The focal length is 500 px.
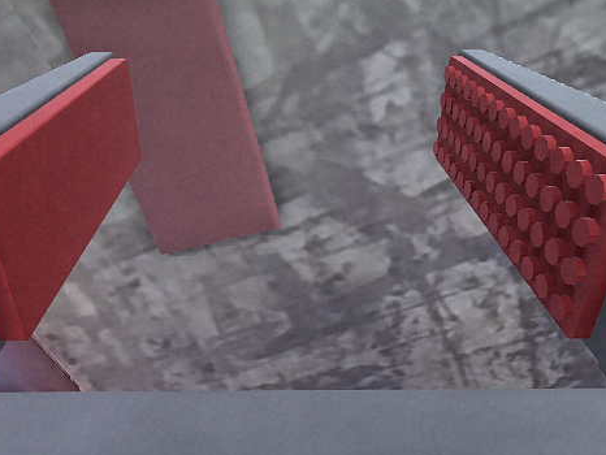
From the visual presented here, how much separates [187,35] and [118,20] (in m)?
0.029

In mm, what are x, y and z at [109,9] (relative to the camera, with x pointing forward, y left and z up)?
(201, 81, 92)

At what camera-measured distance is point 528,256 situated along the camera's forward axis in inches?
2.63

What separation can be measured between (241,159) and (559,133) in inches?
7.48

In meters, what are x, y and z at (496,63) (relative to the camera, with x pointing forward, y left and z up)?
(0.087, -0.033, 0.029)

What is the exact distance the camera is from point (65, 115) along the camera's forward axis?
0.066 meters

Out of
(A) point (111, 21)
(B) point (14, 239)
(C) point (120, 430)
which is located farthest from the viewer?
(A) point (111, 21)

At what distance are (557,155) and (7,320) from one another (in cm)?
6.6

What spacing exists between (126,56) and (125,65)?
13.4 centimetres

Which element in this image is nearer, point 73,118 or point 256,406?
point 256,406

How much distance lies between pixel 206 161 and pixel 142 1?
7.6cm

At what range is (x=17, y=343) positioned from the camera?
29.6cm

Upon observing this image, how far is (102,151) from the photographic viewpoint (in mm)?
80

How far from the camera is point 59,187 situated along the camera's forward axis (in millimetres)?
65

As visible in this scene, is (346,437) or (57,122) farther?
(57,122)

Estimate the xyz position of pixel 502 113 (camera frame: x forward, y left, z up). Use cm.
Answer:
(7.3, -2.9, 1.7)

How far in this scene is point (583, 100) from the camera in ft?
0.219

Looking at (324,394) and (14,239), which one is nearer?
(324,394)

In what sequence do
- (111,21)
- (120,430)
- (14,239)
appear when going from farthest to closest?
1. (111,21)
2. (14,239)
3. (120,430)

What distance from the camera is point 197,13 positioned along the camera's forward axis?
0.667 ft

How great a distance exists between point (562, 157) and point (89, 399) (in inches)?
2.18

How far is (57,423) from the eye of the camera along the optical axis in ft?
0.072

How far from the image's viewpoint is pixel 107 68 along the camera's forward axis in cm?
8.6
